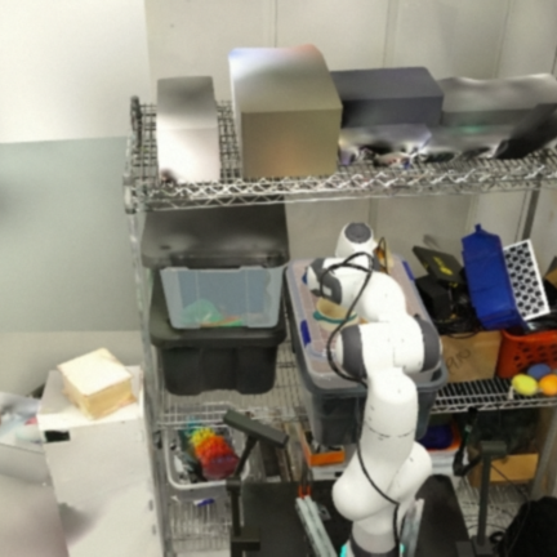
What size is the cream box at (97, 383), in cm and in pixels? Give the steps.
Actual span ≈ 19.4 cm
Edges: (85, 354), (110, 412)
Apparent span = √((110 − 85)² + (412 − 354)²) = 63 px
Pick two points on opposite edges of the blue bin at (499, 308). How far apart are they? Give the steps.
Actual span ≈ 33.7 cm
Edges: (473, 233), (504, 328)
Apparent span = √((504 − 473)² + (328 − 233)²) = 100 px
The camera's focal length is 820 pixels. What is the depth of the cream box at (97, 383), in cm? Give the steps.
Depth = focal length × actual span / apparent span = 820 × 19.4 / 63 = 252.5 cm
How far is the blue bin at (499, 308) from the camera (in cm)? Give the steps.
Depth = focal length × actual span / apparent span = 820 × 33.7 / 100 = 276.3 cm
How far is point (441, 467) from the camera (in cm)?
291.2
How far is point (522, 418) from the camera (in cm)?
300.2
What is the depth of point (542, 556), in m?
2.649
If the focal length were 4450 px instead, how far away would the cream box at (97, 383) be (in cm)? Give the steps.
Depth = focal length × actual span / apparent span = 4450 × 19.4 / 63 = 1370.3 cm
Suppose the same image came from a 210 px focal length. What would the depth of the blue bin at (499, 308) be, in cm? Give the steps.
Depth = focal length × actual span / apparent span = 210 × 33.7 / 100 = 70.8 cm
